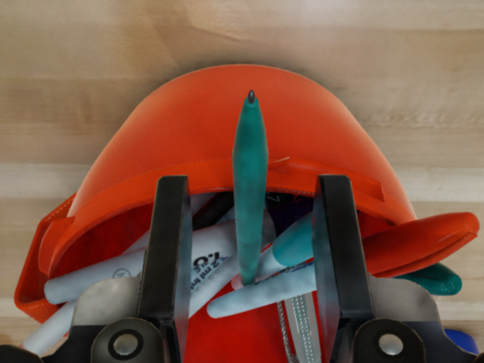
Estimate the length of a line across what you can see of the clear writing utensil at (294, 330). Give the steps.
True size ≈ 1.5 cm
Opposite edges: (282, 333), (317, 327)
Apparent size = √((317 − 282)² + (333 − 327)²) = 36 px
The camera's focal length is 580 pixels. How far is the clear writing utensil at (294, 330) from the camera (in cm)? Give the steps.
Depth = focal length × true size / apparent size = 580 × 1.5 / 36 = 24.2 cm
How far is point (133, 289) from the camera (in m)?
0.110
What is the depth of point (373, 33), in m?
0.220
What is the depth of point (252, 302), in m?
0.226
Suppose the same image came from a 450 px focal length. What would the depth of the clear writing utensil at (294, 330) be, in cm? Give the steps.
Depth = focal length × true size / apparent size = 450 × 1.5 / 36 = 18.8 cm
